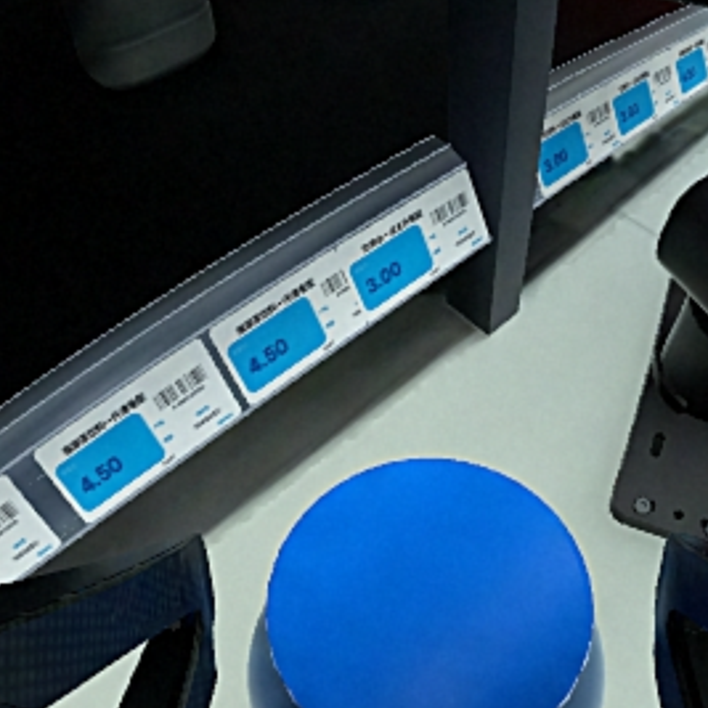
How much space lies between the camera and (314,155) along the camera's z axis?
0.34 metres

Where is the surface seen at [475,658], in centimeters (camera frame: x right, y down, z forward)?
(1.4, 3.6, 7.2)

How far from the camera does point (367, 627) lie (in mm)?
76

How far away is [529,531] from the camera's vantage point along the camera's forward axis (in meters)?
0.08

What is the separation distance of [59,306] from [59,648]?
0.26m

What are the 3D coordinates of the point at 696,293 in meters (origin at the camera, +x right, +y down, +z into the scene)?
(0.145, -0.025, 0.256)

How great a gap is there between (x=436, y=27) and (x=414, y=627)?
16.80 inches

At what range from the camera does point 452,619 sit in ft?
0.25

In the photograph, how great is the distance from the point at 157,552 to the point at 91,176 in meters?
0.32

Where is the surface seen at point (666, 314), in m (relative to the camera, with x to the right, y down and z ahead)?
(0.186, -0.023, 0.365)

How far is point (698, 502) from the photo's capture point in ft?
0.97

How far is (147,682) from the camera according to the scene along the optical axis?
7.9cm

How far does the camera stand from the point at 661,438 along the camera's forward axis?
0.32 meters

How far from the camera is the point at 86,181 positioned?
34.1cm

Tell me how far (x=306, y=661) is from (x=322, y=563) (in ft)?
0.04

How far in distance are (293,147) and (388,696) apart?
0.31 meters

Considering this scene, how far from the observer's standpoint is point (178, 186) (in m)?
0.33

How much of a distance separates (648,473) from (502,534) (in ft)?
0.86
